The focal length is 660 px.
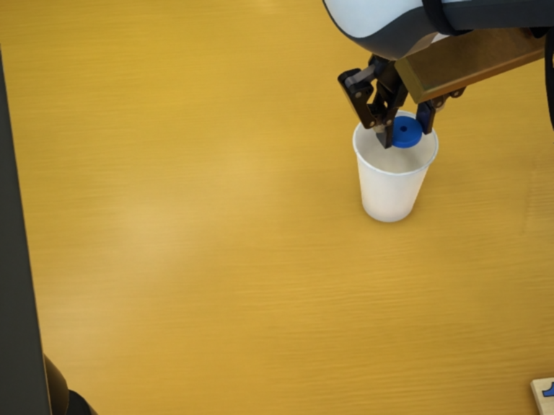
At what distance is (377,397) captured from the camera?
2.131 ft

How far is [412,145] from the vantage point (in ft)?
2.189

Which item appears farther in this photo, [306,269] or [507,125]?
[507,125]

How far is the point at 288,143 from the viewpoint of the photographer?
0.846 meters

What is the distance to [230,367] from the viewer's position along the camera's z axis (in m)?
0.678

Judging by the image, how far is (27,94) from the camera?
93.0 centimetres

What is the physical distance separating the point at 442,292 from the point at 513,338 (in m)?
0.084

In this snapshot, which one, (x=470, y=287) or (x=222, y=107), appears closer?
(x=470, y=287)

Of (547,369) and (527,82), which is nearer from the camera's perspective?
(547,369)

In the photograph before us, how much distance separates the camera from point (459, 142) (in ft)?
2.718

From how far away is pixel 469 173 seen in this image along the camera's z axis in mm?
800

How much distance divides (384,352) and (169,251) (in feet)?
0.879

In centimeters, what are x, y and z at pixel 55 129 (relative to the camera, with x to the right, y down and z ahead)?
(-29.6, -10.5, 88.8)

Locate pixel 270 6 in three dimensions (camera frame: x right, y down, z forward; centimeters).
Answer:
(-0.9, -30.6, 100.7)

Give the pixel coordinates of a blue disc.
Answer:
(410,138)

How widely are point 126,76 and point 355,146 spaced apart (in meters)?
0.402

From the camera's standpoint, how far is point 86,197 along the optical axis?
81.7 cm

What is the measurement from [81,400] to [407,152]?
0.591 meters
